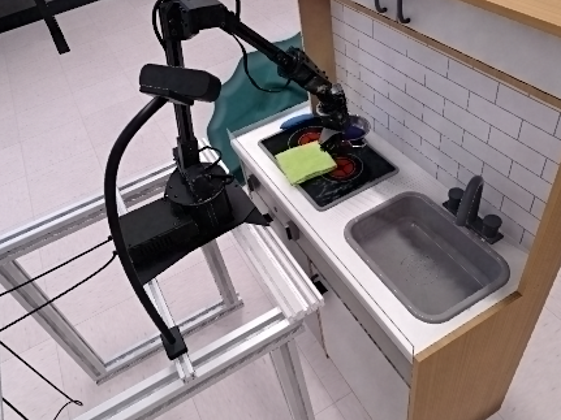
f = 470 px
From where this photo was taken, how far away is the green cloth at <313, 161>?
[1] 154cm
[2] 97cm
[3] 245cm
[4] 61cm
2
Which is farther from the spot the photo was taken from, the spot at <139, 291> or the spot at <298, 208>?
[1] the spot at <139, 291>
[2] the spot at <298, 208>
2
When you look at this picture and think about how far things are from the camera, which would you say is nearer, the spot at <184, 325> or the spot at <42, 302>?
[1] the spot at <184, 325>
[2] the spot at <42, 302>
2
Can you tell how far the spot at <348, 332> is from the camera?
[1] 93cm
[2] 259cm
[3] 155cm
1
what depth is the spot at <283, 139> at
[1] 72cm
[2] 50cm
[3] 154cm
[4] 105cm
4
depth from camera for the spot at <117, 154>
[1] 11cm
[2] 22cm
[3] 46cm
3
What's the spatial distance between the spot at <117, 154> and the green cloth at <313, 161>?
[1] 56cm
[2] 19cm
[3] 96cm
[4] 33cm
1
